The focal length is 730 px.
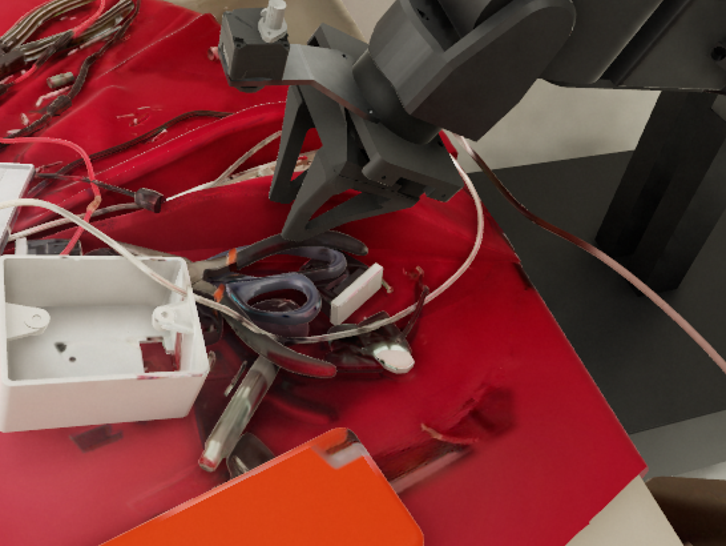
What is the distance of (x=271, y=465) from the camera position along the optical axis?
0.357 m

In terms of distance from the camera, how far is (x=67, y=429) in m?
0.388

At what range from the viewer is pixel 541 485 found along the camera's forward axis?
15.52 inches

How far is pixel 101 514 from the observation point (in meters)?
0.358

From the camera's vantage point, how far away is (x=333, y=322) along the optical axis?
45.3 centimetres

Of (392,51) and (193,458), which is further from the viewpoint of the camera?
(193,458)

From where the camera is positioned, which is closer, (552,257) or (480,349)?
(480,349)

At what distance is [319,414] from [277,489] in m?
0.068

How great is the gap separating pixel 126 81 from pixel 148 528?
41.3cm

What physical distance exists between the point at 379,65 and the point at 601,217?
3.749 ft

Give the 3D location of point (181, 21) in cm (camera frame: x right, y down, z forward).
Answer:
(-17.5, -24.1, 69.1)

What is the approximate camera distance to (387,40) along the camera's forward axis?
34.1cm

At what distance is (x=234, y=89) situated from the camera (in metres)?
0.623

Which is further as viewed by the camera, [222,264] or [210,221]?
[210,221]

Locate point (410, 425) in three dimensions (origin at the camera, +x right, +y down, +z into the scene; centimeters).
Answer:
(2.6, 8.5, 41.1)

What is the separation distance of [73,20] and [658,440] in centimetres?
98.0

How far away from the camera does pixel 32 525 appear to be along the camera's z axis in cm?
35.1

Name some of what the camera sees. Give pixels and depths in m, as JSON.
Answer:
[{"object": "white box", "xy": [55, 308], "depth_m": 0.407}, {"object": "white cable", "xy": [48, 225], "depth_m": 0.458}, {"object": "scissors", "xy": [234, 288], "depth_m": 0.437}]
